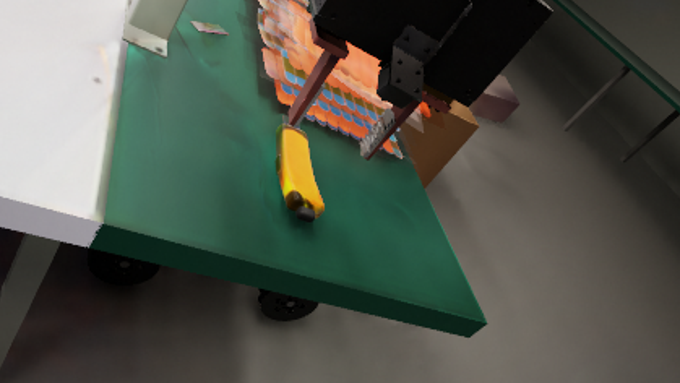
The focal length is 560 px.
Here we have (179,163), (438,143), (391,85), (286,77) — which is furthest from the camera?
(438,143)

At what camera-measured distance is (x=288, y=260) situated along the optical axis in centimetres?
41.6

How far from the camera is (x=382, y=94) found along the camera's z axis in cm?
38.0

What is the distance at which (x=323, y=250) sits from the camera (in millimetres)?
450

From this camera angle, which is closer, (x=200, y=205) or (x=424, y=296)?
(x=200, y=205)

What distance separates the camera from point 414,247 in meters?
0.536

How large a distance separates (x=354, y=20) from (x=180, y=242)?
0.186m

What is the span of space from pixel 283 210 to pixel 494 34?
0.207 meters

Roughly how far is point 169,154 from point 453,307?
0.901 feet

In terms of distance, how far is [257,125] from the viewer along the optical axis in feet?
1.728

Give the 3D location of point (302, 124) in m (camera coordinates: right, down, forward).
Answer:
(-0.039, -0.070, 0.582)

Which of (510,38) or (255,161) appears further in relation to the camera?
(255,161)

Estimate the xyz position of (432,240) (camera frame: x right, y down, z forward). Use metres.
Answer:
(0.091, 0.049, 0.565)

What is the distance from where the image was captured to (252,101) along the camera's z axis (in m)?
0.555

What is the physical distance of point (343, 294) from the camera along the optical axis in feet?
1.443

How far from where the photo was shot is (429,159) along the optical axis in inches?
82.23

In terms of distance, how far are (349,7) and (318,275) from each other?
194mm
